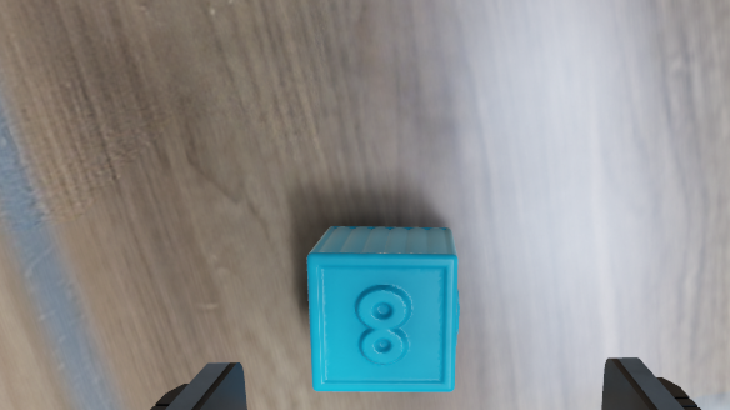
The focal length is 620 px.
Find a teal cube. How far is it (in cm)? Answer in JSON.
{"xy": [378, 285], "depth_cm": 22.4}
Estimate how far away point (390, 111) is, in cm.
26.0
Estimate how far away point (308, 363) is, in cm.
29.1
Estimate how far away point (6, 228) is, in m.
0.269
